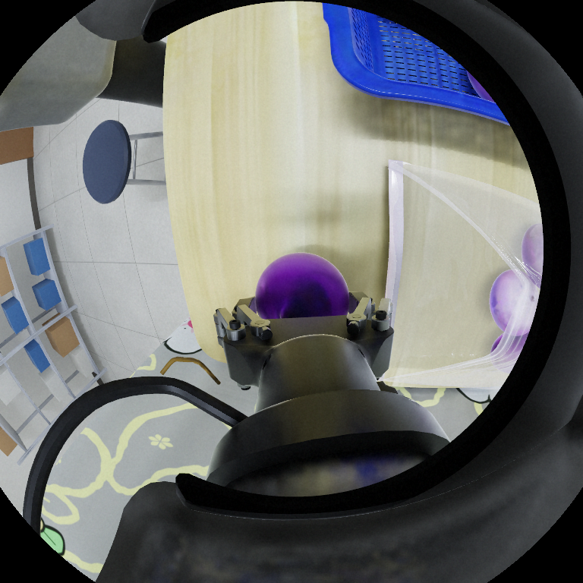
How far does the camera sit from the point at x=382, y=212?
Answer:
23.8cm
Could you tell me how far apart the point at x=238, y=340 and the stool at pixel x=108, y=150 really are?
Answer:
89.4cm
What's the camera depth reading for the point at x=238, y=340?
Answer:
12.0cm
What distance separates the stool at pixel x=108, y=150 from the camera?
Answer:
55.6cm
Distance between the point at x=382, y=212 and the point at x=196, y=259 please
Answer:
25.1cm
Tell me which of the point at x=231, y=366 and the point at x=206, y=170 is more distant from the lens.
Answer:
The point at x=206, y=170
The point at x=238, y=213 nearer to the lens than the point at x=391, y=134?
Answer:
Nope
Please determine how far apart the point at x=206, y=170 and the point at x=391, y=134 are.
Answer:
21.8cm
